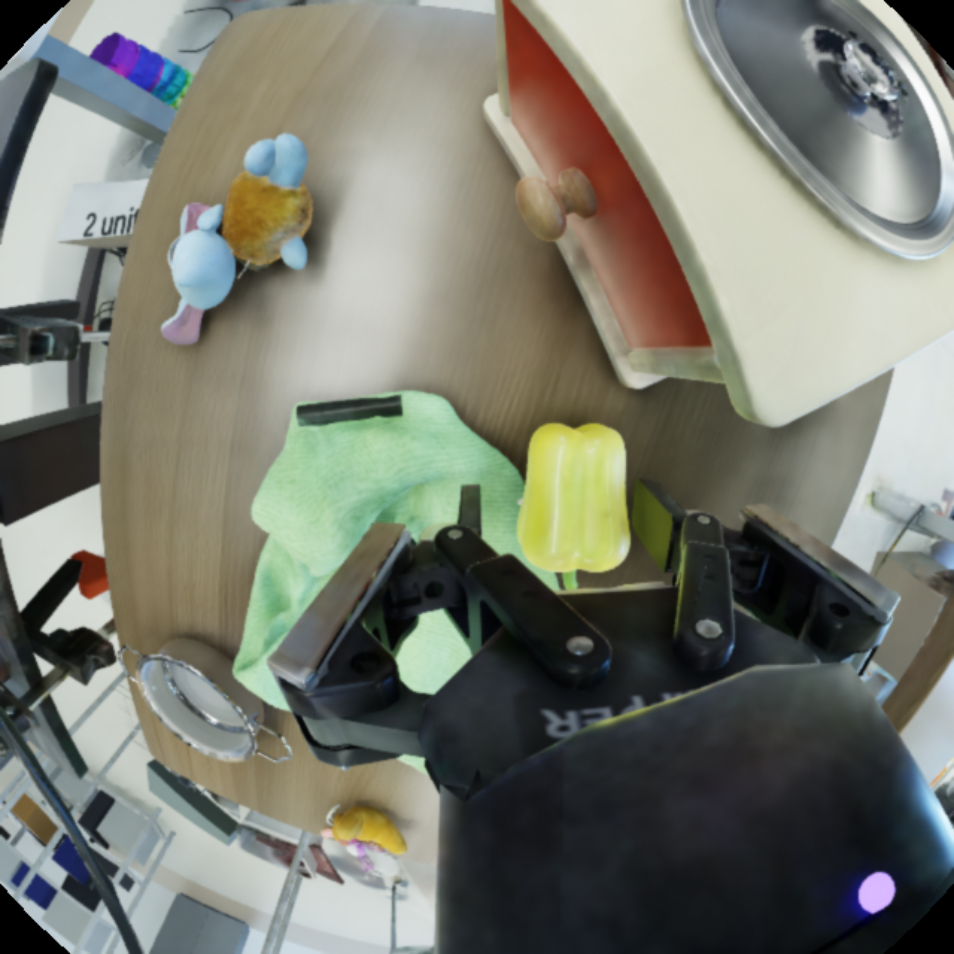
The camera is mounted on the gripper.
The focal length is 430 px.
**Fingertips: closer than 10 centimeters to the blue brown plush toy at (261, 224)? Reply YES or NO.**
NO

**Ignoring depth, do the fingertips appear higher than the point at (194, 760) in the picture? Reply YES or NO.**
YES.

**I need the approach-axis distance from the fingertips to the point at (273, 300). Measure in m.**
Roughly 0.037 meters ahead of the tips.

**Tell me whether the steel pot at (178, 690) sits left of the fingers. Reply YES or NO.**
YES

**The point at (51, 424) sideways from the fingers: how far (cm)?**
I'd say 42.0 centimeters to the left.

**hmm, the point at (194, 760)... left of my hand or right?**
Left, no doubt.

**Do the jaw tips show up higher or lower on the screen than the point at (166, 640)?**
In the image, the jaw tips appear higher than the point at (166, 640).

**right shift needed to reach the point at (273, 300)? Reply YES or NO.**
NO

